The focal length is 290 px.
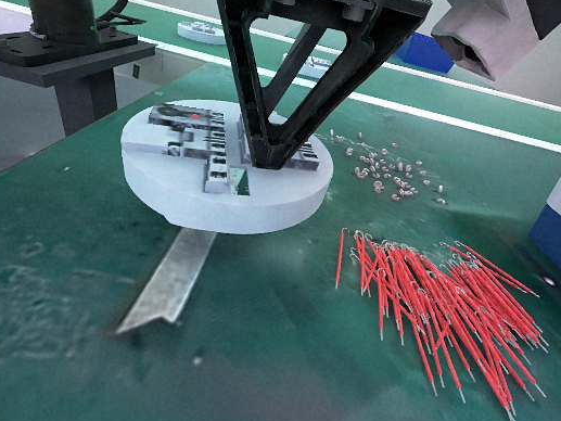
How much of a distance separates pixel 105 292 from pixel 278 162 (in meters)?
0.090

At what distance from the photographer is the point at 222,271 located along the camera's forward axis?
5.34 inches

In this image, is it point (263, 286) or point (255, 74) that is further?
point (263, 286)

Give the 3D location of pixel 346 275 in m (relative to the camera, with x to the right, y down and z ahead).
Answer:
(0.034, 0.033, 0.153)

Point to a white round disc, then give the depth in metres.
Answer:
[191,139], 0.128 metres

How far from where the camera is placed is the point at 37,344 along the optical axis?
0.310ft

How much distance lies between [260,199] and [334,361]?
7.0 cm

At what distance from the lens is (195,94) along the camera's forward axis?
0.306 metres

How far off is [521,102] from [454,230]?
0.843m

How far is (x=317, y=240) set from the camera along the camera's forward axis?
169 mm

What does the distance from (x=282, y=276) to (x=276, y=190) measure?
0.046 meters

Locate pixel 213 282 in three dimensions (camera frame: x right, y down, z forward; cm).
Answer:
(-3.1, 3.2, 13.0)

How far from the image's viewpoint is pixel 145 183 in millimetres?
111

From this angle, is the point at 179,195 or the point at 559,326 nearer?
the point at 179,195

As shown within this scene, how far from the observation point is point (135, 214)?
150 millimetres

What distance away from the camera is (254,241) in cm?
15.6

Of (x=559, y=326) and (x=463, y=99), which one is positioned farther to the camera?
(x=463, y=99)

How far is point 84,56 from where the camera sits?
319 mm
